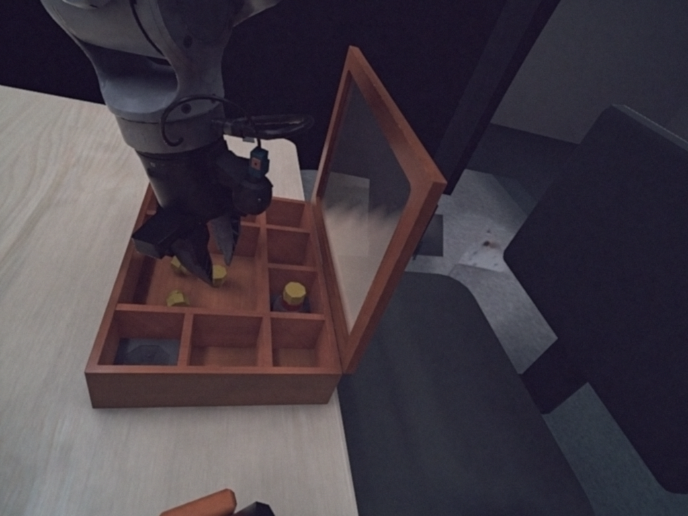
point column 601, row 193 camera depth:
0.59 m
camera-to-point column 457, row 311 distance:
0.76 m
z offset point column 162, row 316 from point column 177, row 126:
0.07 m
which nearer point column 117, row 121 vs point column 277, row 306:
point column 117, row 121
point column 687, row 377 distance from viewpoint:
0.47 m
